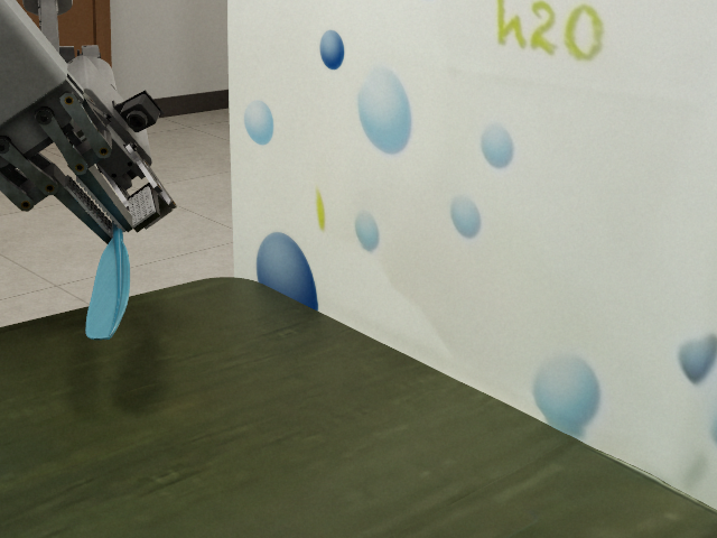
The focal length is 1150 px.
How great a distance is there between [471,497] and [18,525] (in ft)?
0.822

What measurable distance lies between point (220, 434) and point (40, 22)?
0.647 meters

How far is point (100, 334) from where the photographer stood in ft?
2.502

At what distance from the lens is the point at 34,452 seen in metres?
0.737

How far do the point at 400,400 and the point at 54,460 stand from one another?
0.224 m

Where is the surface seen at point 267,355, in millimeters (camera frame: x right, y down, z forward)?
(-66, 63, 869)

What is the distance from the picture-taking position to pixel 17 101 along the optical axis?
800 millimetres

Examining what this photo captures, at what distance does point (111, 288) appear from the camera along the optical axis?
80.3cm

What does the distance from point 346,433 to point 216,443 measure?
0.082 m

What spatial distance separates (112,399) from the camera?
0.802 metres

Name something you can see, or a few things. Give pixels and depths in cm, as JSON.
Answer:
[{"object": "blue feather quill pen", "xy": [114, 281], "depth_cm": 80.7}]

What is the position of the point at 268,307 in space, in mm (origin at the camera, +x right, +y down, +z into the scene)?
(-72, 30, 955)

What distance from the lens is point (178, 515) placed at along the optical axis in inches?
26.48

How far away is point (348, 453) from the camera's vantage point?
73.7 centimetres

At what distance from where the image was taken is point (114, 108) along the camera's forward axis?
3.426 ft
